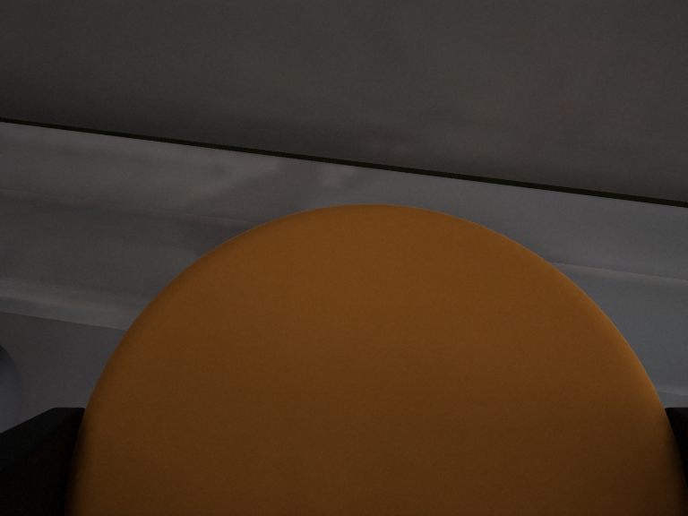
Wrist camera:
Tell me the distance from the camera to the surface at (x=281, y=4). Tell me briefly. About 10.6 cm from the camera.
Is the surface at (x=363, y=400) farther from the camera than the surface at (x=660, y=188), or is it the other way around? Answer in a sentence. The surface at (x=660, y=188), it's more distant.
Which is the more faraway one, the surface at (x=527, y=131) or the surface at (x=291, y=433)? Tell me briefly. The surface at (x=527, y=131).
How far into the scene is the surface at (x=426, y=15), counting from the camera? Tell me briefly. 10.4 cm from the camera.
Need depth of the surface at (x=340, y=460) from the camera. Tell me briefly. 6.6 cm.
